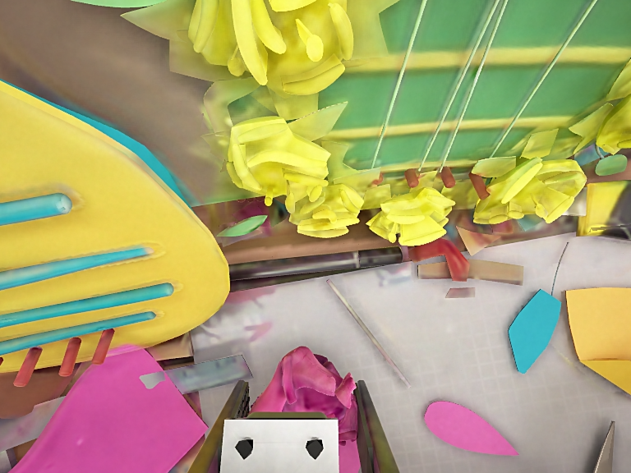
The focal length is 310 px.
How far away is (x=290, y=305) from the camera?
0.224 m

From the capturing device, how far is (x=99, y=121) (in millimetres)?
111

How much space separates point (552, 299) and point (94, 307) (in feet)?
0.912

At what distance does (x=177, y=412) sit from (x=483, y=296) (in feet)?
0.767

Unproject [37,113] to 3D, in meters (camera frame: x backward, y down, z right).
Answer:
(-0.086, -0.034, -0.078)

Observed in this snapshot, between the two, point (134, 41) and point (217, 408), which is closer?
point (134, 41)

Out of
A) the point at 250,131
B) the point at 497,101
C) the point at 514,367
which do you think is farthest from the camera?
the point at 514,367

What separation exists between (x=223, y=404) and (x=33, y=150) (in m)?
0.198

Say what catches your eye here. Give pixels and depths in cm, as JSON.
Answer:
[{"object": "tan strip", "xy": [475, 272], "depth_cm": 21.3}, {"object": "translucent blue-grey strip", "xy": [215, 373], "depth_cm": 22.3}, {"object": "small teal scrap", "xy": [541, 321], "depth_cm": 20.6}, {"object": "tan triangular scrap", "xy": [475, 246], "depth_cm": 21.4}, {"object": "pink petal", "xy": [462, 424], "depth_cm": 20.6}]

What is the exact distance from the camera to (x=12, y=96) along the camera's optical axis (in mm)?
81

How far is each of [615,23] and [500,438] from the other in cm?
23.3

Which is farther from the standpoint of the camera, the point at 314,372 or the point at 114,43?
the point at 314,372

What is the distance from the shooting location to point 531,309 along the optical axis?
8.16 inches

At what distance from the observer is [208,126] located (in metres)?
0.130

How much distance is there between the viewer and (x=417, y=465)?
0.692 ft

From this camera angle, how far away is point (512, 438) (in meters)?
0.208

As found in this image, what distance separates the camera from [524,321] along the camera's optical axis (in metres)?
0.207

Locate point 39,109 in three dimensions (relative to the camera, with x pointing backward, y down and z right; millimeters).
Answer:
(-85, -35, -76)
